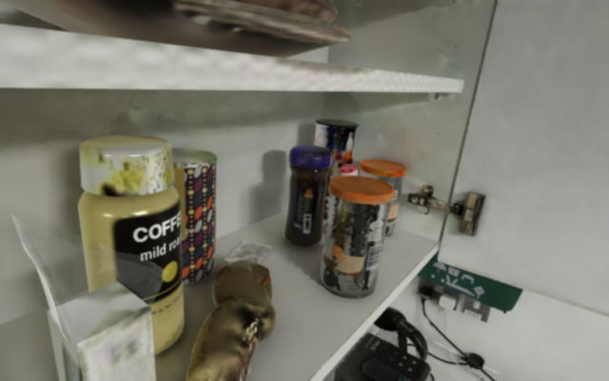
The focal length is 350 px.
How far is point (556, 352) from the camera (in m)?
1.100
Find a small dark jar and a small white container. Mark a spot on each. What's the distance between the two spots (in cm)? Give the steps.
Small dark jar: pixel (298, 221), depth ≈ 52.3 cm
Small white container: pixel (90, 321), depth ≈ 17.5 cm
Offset in the image plane ≈ 9.9 cm
Depth offset = 52.3 - 17.5 = 34.8 cm
Straight-line distance = √(offset in the image plane² + depth offset²) = √(9.9² + 34.8²) = 36.2 cm
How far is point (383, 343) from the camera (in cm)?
97.5
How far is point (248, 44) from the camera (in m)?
0.213
